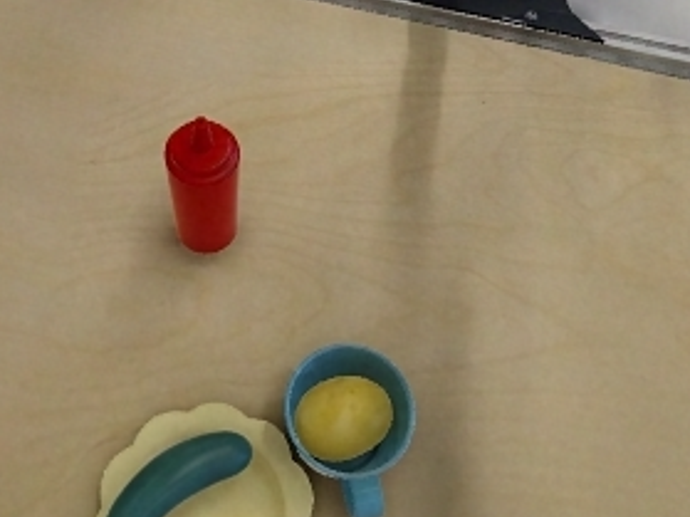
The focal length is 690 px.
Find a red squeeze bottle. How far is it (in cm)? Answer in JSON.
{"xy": [216, 174], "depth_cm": 30.5}
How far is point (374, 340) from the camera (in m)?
0.360
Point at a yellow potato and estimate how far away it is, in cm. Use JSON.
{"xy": [354, 416], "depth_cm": 30.0}
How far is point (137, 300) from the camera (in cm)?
36.2
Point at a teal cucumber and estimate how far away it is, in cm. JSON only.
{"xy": [164, 481], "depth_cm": 29.0}
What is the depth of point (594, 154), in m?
0.434
